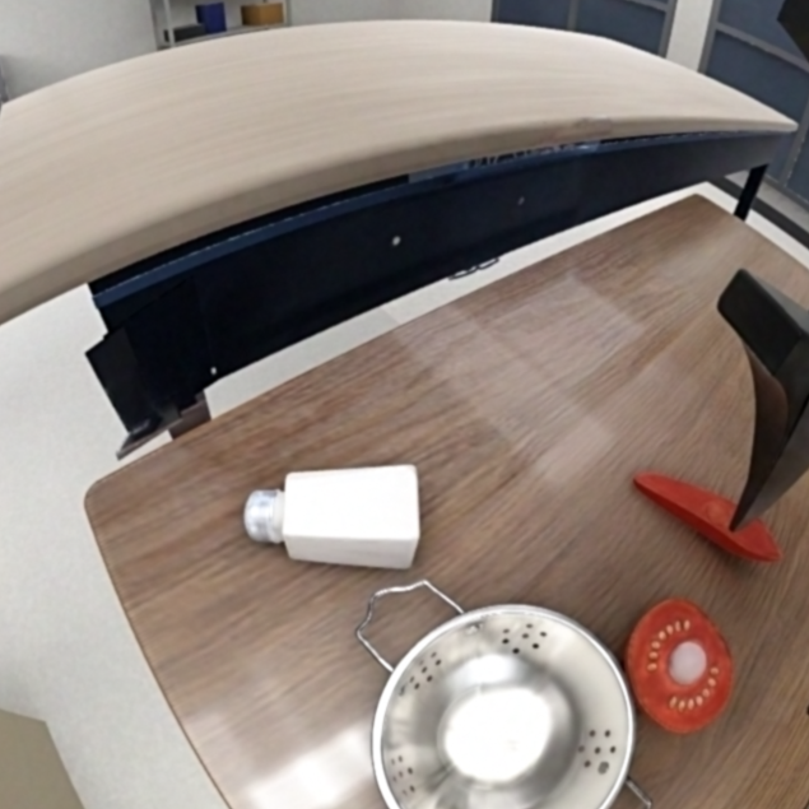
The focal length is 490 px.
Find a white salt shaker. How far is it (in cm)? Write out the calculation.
Pixel: (357, 506)
Edge pixels: (244, 517), (418, 517)
Span in pixels = 418 − 244 = 174 px
True span ≈ 7.5 cm
Depth = focal length × true span / span in pixels = 490 × 7.5 / 174 = 21.1 cm
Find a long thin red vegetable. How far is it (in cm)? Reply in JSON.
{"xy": [706, 514], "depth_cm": 20.8}
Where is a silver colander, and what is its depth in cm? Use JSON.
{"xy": [554, 725], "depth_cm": 15.7}
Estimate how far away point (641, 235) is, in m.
0.413
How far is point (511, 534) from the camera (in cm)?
22.4
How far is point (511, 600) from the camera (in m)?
0.203
